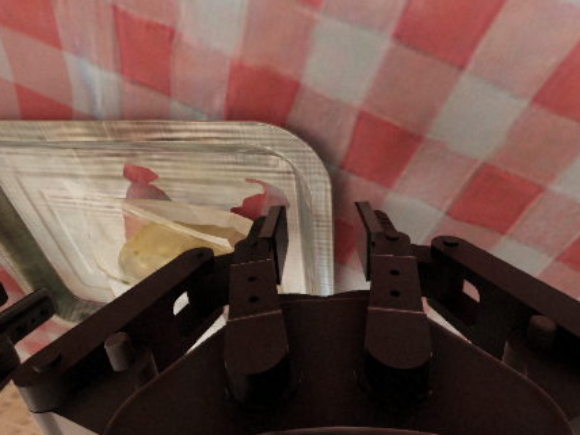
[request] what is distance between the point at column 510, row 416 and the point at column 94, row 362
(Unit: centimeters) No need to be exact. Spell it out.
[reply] eight centimetres
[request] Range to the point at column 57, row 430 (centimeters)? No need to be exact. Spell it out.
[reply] seven centimetres
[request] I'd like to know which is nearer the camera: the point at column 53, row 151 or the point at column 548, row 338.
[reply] the point at column 548, row 338
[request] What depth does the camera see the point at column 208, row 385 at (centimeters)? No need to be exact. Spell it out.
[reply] seven centimetres
